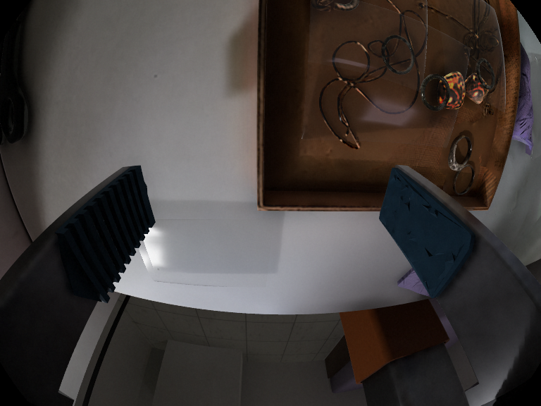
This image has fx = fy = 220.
depth reading for the small clear bag at (211, 251) (cm) = 11.8
nearest to cam (the surface at (128, 190)|the silver ring at (461, 165)) = surface at (128, 190)
the surface at (63, 244) camera distance (cm) = 3.2
the small clear bag at (211, 251) → the surface at (360, 201) length (cm) = 8.4
which nearer the surface at (287, 57) vs the surface at (360, 201) = surface at (287, 57)
